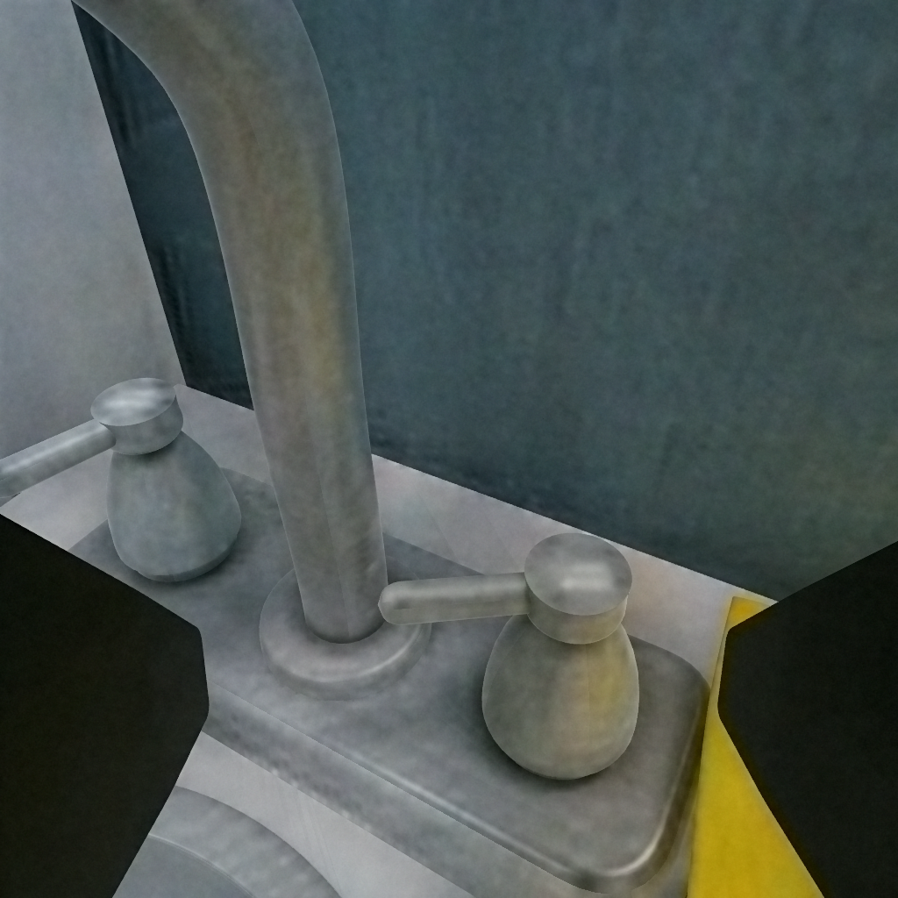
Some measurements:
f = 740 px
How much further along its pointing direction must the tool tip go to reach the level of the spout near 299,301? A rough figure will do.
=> 3 cm
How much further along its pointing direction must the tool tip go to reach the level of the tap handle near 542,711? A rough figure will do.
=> 3 cm
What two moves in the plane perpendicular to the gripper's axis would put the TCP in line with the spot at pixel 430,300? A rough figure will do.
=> left by 1 cm, up by 3 cm
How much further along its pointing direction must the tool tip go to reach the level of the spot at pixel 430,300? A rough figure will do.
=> 11 cm
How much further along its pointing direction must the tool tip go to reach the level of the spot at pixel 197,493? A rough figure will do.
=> 8 cm
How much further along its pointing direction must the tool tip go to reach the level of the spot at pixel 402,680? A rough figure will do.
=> 6 cm
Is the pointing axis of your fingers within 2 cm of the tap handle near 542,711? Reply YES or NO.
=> NO
